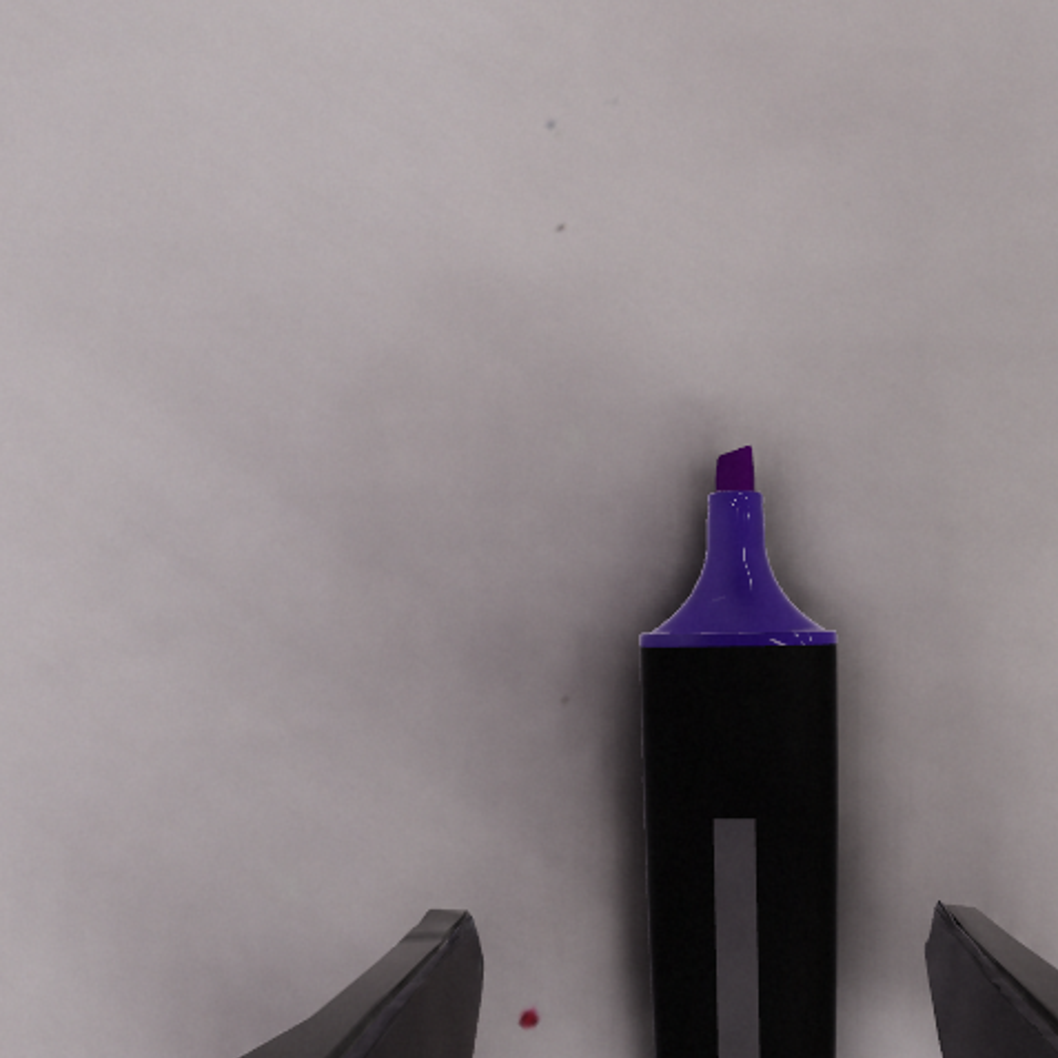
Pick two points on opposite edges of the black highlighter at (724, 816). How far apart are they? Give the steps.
Real size ~ 2.7 cm
Opposite edges: (643, 816), (838, 816)
Apparent size = 838 - 643 = 195 px
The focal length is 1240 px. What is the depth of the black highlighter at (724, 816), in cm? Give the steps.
Depth = focal length * real size / apparent size = 1240 * 2.7 / 195 = 17.2 cm
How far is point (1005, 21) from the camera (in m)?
0.178
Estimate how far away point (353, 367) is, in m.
0.191
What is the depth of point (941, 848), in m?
0.178
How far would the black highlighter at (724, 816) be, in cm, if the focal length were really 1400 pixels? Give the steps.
Depth = focal length * real size / apparent size = 1400 * 2.7 / 195 = 19.4 cm
